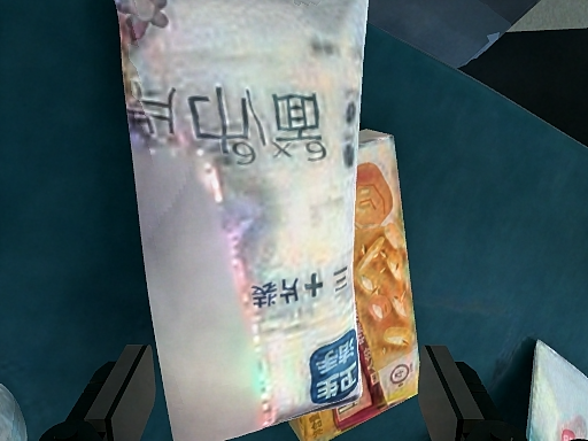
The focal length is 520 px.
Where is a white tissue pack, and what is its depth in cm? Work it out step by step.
Pixel: (263, 147)
Edge pixels: (139, 220), (354, 220)
Size in the image = 354 − 139 = 215 px
Physical size ≈ 8.3 cm
Distance = focal length × physical size / size in the image = 520 × 8.3 / 215 = 20.1 cm
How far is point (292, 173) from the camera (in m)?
0.191
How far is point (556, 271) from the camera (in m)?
0.354
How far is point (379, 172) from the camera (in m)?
0.241
